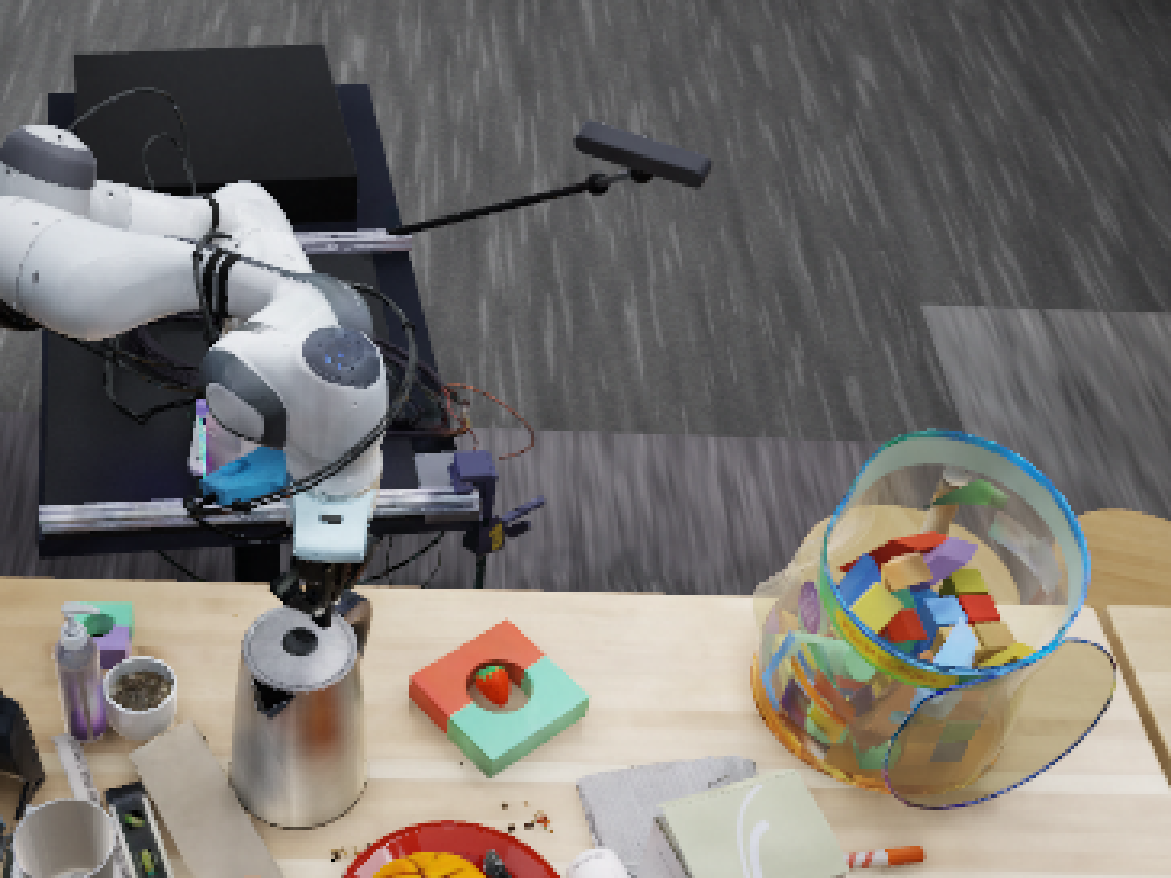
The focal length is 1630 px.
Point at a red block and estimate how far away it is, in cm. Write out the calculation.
Position in the image: (497, 644)
Edge pixels: (421, 707), (530, 641)
Apparent size = sqrt((530 - 421)**2 + (707 - 641)**2) = 127 px
Actual size ~ 15.4 cm
Distance from the camera = focal length * actual size / apparent size = 1630 * 15.4 / 127 = 197.7 cm
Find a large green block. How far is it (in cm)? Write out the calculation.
Position in the image: (558, 689)
Edge pixels: (463, 752), (572, 679)
Apparent size = sqrt((572 - 463)**2 + (752 - 679)**2) = 131 px
Actual size ~ 15.6 cm
Distance from the camera = focal length * actual size / apparent size = 1630 * 15.6 / 131 = 194.1 cm
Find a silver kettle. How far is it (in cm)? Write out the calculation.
Position in the image: (297, 770)
Edge pixels: (235, 706), (363, 710)
Apparent size = sqrt((363 - 235)**2 + (710 - 706)**2) = 128 px
Actual size ~ 13.2 cm
Distance from the camera = focal length * actual size / apparent size = 1630 * 13.2 / 128 = 168.1 cm
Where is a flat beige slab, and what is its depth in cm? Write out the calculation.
Position in the image: (188, 776)
Edge pixels: (170, 837), (237, 799)
Apparent size = sqrt((237 - 170)**2 + (837 - 799)**2) = 77 px
Actual size ~ 8.3 cm
Distance from the camera = focal length * actual size / apparent size = 1630 * 8.3 / 77 = 175.7 cm
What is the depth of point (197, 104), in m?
2.725
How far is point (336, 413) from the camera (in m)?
1.386
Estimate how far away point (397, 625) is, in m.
1.976
